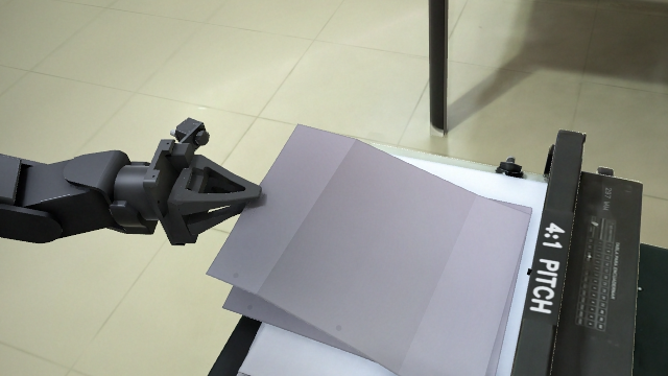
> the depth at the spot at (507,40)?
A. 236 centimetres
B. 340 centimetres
A.
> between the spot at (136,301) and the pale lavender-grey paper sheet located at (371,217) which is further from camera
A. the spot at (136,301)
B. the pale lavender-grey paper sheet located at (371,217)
A.
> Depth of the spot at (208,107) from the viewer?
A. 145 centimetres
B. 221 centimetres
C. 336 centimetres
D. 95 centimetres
B.
